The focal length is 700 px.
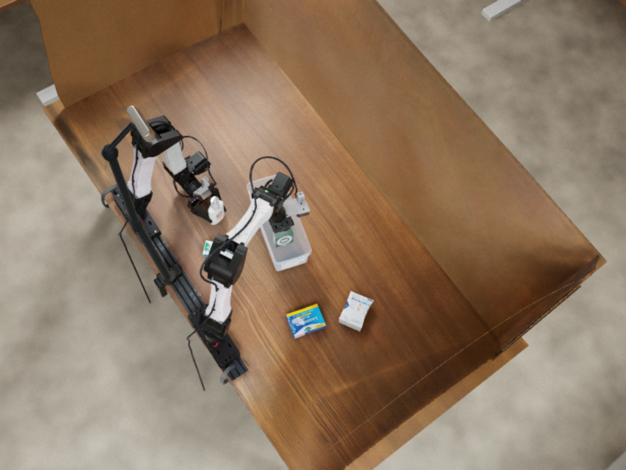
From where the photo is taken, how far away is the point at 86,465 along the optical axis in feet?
8.968

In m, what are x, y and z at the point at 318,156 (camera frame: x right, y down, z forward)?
(0.019, -0.284, 2.532)

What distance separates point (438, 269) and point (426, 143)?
525 millimetres

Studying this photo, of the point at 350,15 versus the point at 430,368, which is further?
the point at 430,368

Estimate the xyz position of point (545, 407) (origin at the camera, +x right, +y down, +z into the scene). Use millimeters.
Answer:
(988, 734, 2953)

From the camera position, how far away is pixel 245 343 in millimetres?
2224

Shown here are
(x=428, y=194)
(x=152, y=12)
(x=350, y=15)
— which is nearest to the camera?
(x=350, y=15)

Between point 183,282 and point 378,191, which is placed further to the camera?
point 378,191

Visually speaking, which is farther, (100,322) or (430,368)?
(100,322)

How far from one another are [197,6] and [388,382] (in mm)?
1497

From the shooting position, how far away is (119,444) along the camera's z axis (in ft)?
9.105

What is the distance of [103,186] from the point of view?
7.947 feet

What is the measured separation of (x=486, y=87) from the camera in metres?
3.640

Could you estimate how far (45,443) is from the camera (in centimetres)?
275.9

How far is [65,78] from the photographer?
7.968 ft

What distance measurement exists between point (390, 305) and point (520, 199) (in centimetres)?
68.4

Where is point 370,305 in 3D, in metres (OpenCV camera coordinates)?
(0.186, 0.230, 2.268)

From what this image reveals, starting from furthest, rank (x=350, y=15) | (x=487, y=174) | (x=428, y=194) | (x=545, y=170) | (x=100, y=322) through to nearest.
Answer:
(x=545, y=170)
(x=100, y=322)
(x=428, y=194)
(x=350, y=15)
(x=487, y=174)

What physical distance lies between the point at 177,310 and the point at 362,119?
1.251m

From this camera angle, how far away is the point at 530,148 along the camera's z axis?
11.482 feet

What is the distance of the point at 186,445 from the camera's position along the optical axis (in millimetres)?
2791

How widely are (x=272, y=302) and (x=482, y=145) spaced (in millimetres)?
877

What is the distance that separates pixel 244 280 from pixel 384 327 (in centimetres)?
48.4
